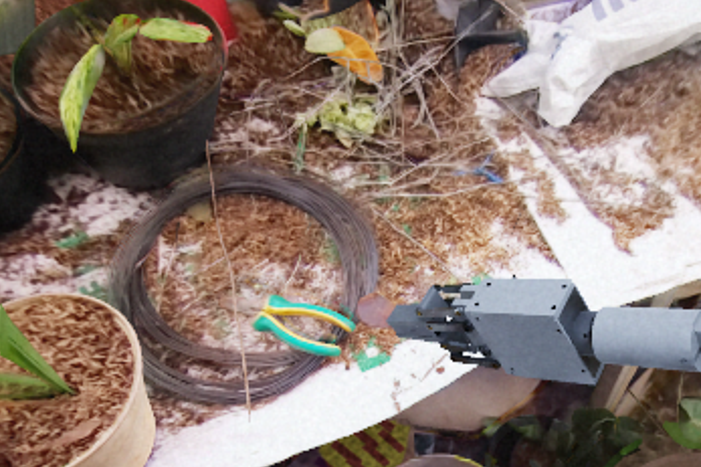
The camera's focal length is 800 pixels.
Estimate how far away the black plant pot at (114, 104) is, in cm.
95.4
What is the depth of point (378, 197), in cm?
102.6
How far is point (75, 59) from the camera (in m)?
0.953
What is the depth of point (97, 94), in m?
0.925
